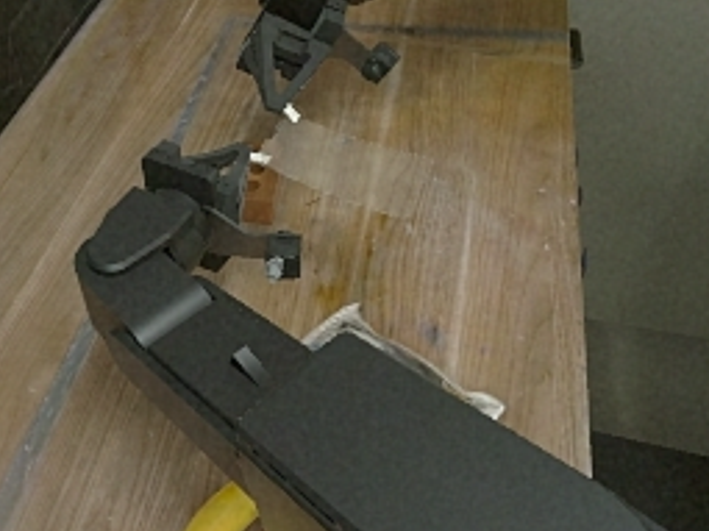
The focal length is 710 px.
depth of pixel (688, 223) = 162.9 centimetres
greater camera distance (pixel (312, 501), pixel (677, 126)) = pixel (677, 126)
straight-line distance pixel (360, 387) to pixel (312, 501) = 5.9 centimetres
